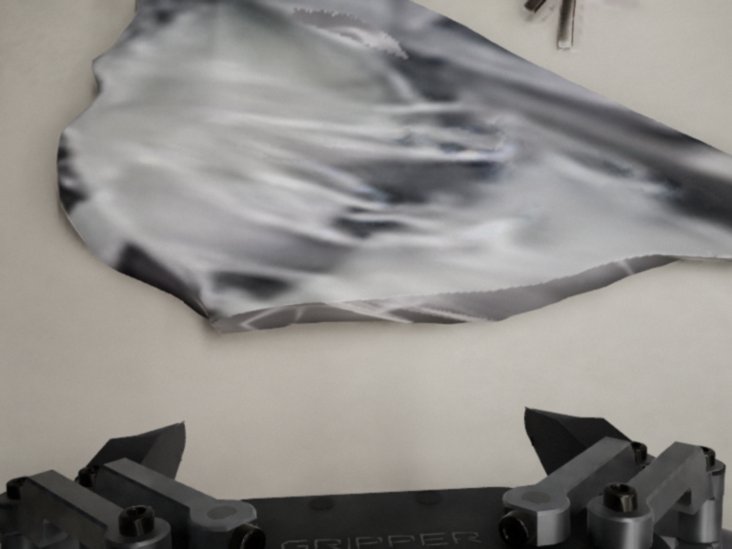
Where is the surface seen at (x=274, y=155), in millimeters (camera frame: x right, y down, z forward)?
(-48, -62, 380)

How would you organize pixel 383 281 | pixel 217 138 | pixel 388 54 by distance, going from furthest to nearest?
pixel 388 54 > pixel 217 138 > pixel 383 281

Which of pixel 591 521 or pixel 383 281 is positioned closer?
pixel 591 521

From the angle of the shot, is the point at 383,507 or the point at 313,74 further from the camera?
the point at 313,74

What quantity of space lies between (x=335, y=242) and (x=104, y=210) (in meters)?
0.114

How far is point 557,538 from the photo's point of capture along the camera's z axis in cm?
11.7

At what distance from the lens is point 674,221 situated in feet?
1.247

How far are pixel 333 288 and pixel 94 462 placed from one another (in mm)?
185

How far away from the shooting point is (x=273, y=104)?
15.53 inches

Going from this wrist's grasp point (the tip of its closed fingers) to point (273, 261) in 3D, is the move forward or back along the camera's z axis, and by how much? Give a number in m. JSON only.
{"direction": "forward", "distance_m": 0.121}

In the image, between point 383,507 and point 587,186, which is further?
point 587,186

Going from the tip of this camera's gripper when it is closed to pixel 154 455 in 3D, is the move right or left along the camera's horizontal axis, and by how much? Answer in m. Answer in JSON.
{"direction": "left", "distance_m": 0.048}

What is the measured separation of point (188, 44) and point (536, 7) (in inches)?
8.14

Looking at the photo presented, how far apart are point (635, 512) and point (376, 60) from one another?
331 mm

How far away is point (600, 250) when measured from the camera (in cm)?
37.0

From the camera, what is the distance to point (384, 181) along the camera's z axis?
1.255ft

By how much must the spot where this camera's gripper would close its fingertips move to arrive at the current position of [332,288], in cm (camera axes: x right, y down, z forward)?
(-1.2, -3.7, 10.9)

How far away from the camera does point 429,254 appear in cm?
35.5

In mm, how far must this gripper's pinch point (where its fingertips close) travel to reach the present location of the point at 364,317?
128

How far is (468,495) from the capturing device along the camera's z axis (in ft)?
0.452

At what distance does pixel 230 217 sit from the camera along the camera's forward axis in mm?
360

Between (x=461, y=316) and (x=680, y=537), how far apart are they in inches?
8.31

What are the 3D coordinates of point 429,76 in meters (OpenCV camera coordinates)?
(0.034, -0.107, 0.394)

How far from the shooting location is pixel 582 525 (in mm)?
124

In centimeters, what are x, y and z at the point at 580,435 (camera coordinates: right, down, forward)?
(5.2, 3.9, 17.6)

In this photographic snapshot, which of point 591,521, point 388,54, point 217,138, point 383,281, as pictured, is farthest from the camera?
point 388,54

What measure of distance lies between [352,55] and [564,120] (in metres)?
0.122
